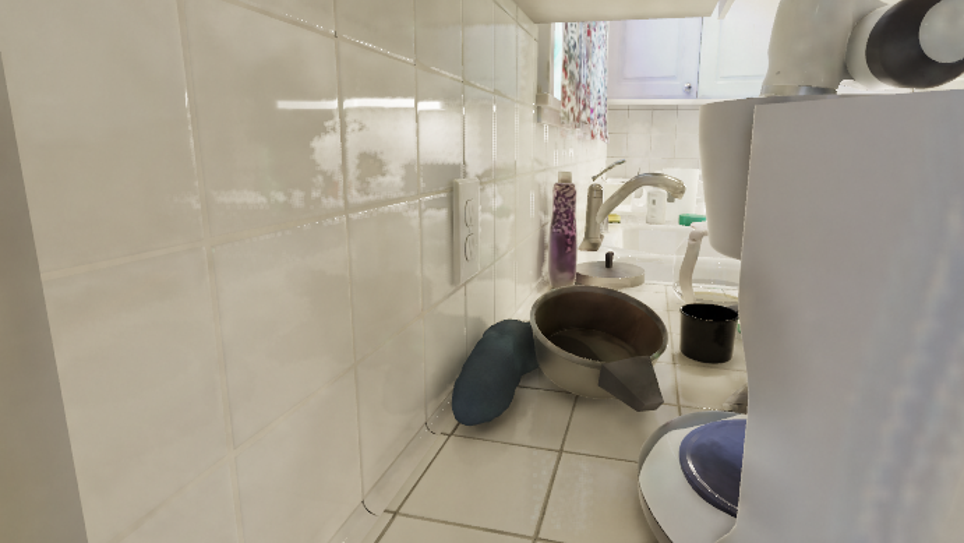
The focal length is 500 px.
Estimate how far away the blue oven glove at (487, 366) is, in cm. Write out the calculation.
True size: about 6.4 cm
Edge pixels: (470, 353), (516, 388)
Size in pixels = sqrt((516 - 470)^2 + (388 - 353)^2) = 58 px
Depth = focal length * true size / size in pixels = 500 * 6.4 / 58 = 55.2 cm
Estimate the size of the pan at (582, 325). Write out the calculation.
True size: about 14.5 cm
Edge pixels: (531, 324), (658, 359)
Size in pixels = sqrt((658 - 531)^2 + (359 - 324)^2) = 132 px
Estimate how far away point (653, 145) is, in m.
2.36
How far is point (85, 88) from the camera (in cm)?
17.8
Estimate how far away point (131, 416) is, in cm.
20.1
